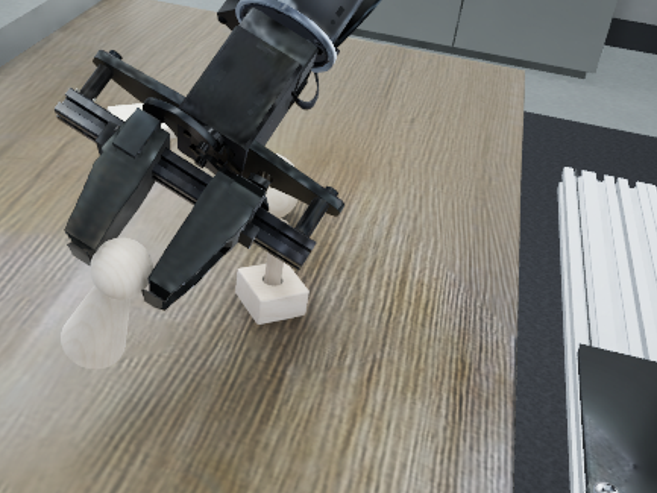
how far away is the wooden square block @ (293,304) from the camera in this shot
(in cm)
Estimated at 46.7 centimeters.
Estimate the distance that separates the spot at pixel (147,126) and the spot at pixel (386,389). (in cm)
It's about 19.5 centimeters.
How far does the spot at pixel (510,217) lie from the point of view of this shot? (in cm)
59.7 centimeters or so.
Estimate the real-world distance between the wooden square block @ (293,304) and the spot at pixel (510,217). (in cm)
They're about 19.3 centimeters apart.
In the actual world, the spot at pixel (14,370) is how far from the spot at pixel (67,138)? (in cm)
Best guess: 23.6 centimeters.
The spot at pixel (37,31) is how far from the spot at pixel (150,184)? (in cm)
~51.7 centimeters
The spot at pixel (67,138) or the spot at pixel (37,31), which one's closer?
The spot at pixel (67,138) is the nearer one.
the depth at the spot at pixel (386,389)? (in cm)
The depth is 43.7 centimeters.
